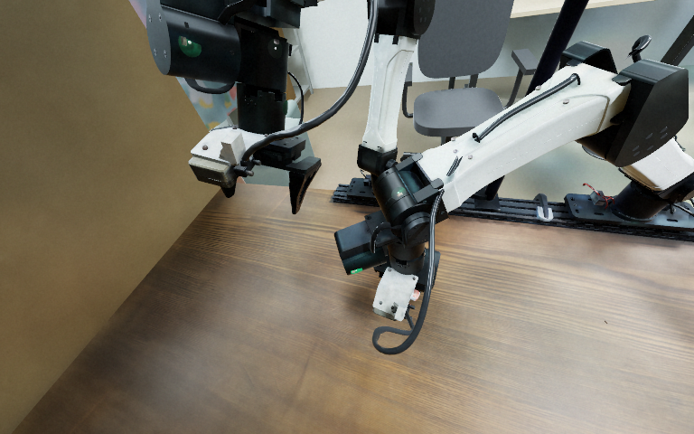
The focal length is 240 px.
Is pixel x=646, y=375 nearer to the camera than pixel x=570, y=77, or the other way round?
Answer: pixel x=570, y=77
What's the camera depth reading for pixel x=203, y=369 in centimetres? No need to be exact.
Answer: 46
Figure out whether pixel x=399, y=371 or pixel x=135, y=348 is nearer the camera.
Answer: pixel x=399, y=371
